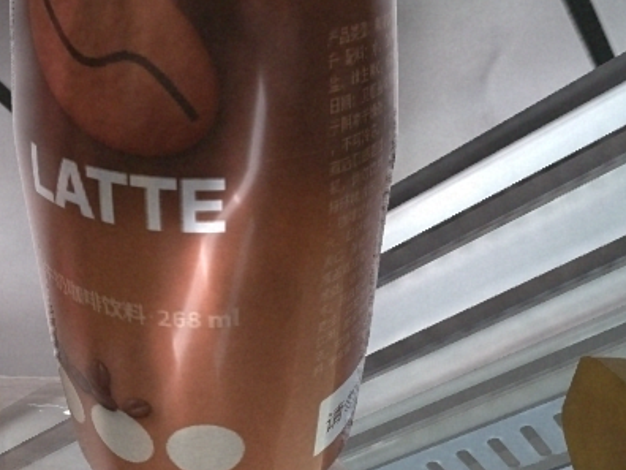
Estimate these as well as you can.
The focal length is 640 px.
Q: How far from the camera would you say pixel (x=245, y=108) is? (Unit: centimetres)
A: It's roughly 7 centimetres from the lens.
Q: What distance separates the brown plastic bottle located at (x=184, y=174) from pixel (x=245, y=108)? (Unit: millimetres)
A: My estimate is 11 millimetres.
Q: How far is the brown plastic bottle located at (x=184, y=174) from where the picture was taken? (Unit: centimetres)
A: Estimated at 7 centimetres.
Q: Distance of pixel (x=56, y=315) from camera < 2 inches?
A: nope
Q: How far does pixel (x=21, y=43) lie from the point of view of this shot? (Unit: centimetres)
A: 8 centimetres or so.
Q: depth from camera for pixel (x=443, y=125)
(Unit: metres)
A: Approximately 0.14 metres.
